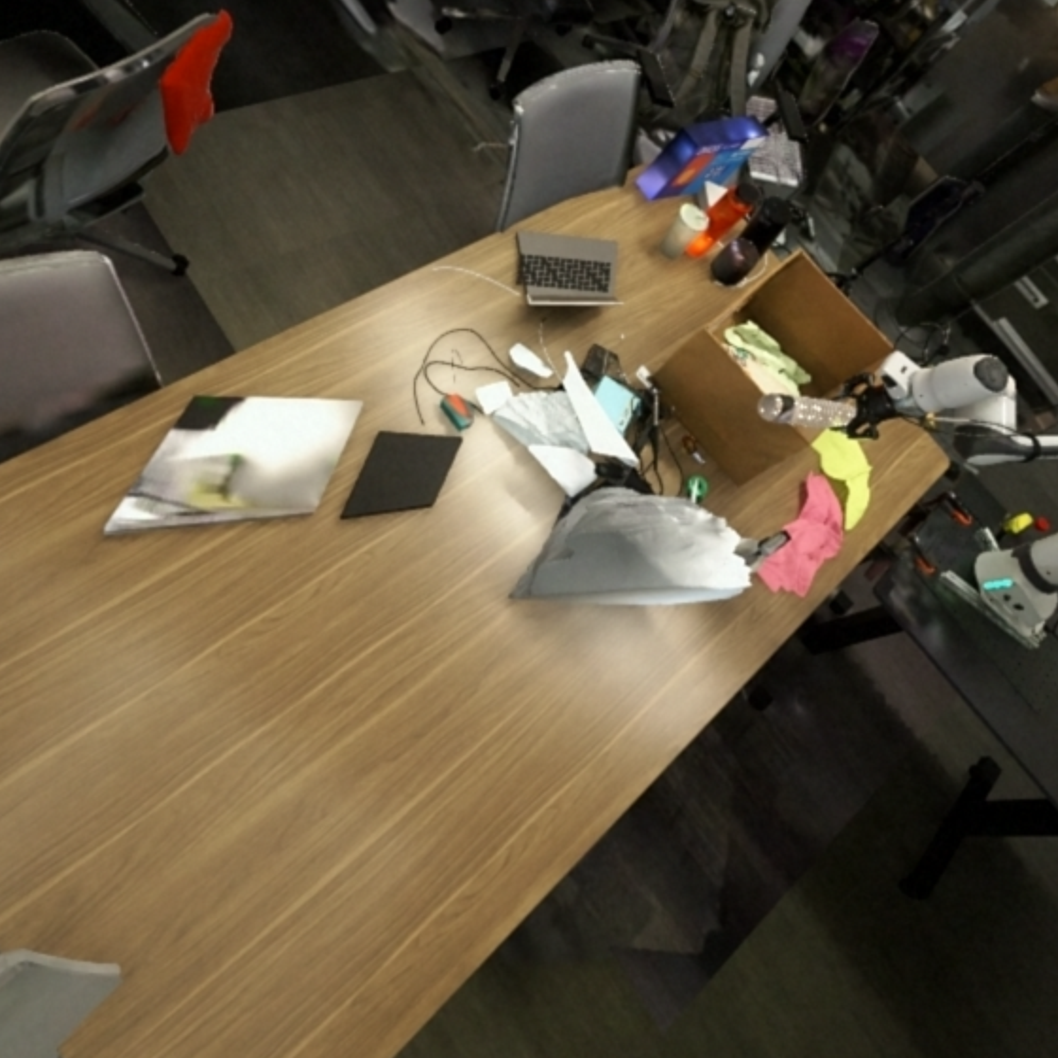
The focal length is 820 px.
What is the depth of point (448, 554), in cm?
172.1
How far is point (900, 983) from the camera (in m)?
2.399
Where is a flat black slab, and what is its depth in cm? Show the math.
Position in the image: (420, 461)
Edges: (364, 461), (438, 494)
Span in the image = √((438 - 364)² + (494 - 461)²) = 81 px
Actual span ≈ 17.1 cm
Depth = focal length · actual span / span in the image = 820 · 17.1 / 81 = 173.1 cm
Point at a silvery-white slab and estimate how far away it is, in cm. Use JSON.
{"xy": [212, 482], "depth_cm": 159.2}
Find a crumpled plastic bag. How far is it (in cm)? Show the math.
Position in the image: (679, 552)
Edges: (542, 546), (736, 546)
Span in the image = 736 - 542 = 194 px
Actual span ≈ 39.1 cm
Depth = focal length · actual span / span in the image = 820 · 39.1 / 194 = 165.3 cm
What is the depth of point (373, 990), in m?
1.364
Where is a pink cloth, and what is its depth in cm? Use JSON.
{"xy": [786, 573], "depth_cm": 197.4}
